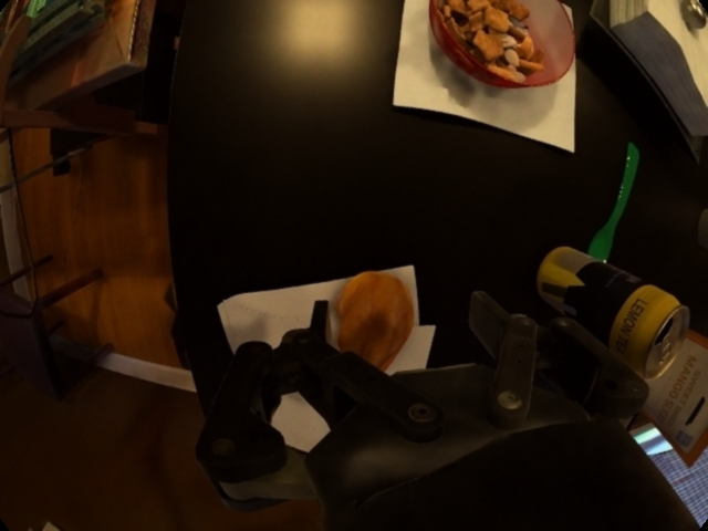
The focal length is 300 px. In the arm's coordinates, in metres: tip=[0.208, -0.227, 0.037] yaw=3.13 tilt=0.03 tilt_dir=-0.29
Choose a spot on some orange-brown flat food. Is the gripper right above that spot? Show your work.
Orange-brown flat food: at (370, 315)
Going straight down, the gripper lands at: (385, 266)
Error right in the picture ≈ -0.014 m
Error up in the picture ≈ -0.034 m
Picture right, in the arm's axes = (cos(yaw), sin(yaw)) = (cos(3.13), sin(3.13)) = (-1.000, 0.012)
Picture up, in the arm's axes = (-sin(yaw), cos(yaw)) = (-0.012, -1.000)
Move = error right * picture right + error up * picture up = -0.014 * (-1.000, 0.012) + (-0.034) * (-0.012, -1.000) = (0.014, 0.034) m
Goal = tip + move = (0.208, -0.227) + (0.014, 0.034) = (0.222, -0.193) m
Distance to move = sqrt(0.014^2 + 0.034^2) = 0.037 m
Lined up (within 0.02 m)? 0.037 >= 0.02, so no
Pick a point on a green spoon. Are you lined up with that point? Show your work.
Green spoon: at (605, 239)
Going straight down, the gripper lands at: (385, 266)
Error right in the picture ≈ 0.233 m
Error up in the picture ≈ 0.021 m
Picture right, in the arm's axes = (cos(yaw), sin(yaw)) = (cos(3.13), sin(3.13)) = (-1.000, 0.012)
Picture up, in the arm's axes = (-sin(yaw), cos(yaw)) = (-0.012, -1.000)
Move = error right * picture right + error up * picture up = 0.233 * (-1.000, 0.012) + 0.021 * (-0.012, -1.000) = (-0.233, -0.018) m
Goal = tip + move = (0.208, -0.227) + (-0.233, -0.018) = (-0.025, -0.245) m
Distance to move = sqrt((-0.233)^2 + (-0.018)^2) = 0.234 m
Lined up (within 0.02 m)? 0.234 >= 0.02, so no
